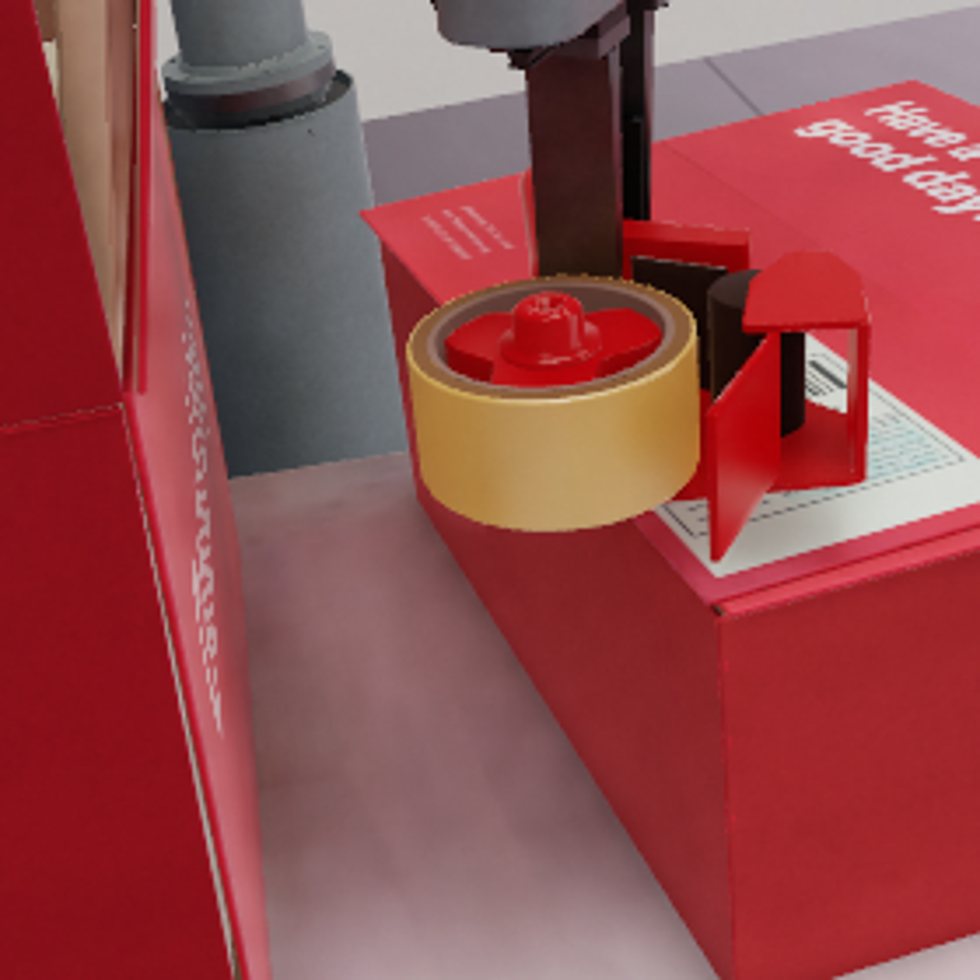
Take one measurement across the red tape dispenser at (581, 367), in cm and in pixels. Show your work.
Actual size ≈ 14.2 cm
Edges: (420, 322), (867, 447)
Apparent size = √((867 - 420)² + (447 - 322)²) = 464 px
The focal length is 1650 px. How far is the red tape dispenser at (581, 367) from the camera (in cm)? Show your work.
Depth = focal length · actual size / apparent size = 1650 · 14.2 / 464 = 50.5 cm
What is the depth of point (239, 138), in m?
1.234
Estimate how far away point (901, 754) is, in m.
0.563
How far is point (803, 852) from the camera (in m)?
0.573
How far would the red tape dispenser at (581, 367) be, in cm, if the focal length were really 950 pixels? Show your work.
Depth = focal length · actual size / apparent size = 950 · 14.2 / 464 = 29.1 cm
